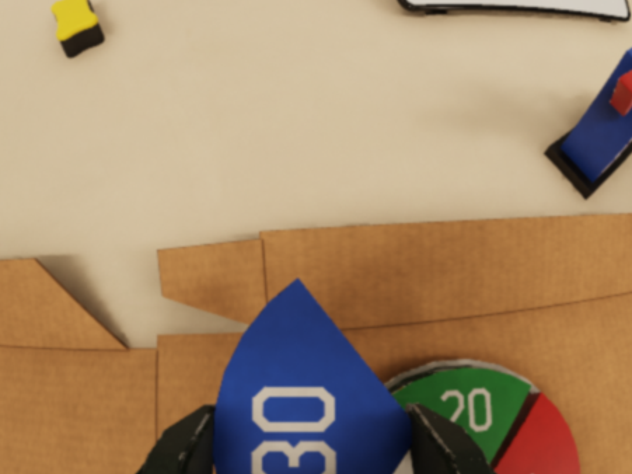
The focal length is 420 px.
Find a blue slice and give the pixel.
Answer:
(294, 434)

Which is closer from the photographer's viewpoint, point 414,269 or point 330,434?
point 330,434

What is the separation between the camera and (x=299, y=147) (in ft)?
0.74

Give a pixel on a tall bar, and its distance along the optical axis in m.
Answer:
[589, 133], 0.200 m

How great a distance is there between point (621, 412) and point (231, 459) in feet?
0.64

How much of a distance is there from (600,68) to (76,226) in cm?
41.5

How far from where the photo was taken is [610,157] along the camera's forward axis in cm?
19.4

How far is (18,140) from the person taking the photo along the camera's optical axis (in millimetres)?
227

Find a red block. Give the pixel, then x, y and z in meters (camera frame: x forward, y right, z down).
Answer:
[621,96], at (0.147, 0.140, -0.064)

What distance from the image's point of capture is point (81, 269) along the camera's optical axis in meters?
0.19

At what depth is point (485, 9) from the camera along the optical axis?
0.941ft

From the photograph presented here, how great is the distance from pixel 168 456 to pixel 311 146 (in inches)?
7.22

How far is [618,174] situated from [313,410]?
26.2cm

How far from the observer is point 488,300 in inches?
7.14

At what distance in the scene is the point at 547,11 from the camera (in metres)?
0.30

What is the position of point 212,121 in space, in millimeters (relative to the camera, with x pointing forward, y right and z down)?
(233, -61, -68)

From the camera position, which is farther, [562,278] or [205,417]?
[562,278]

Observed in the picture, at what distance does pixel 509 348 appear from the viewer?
17.5cm

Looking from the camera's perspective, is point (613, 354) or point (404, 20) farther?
point (404, 20)

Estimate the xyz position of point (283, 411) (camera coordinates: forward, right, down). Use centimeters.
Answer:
(9.7, -0.8, 4.3)
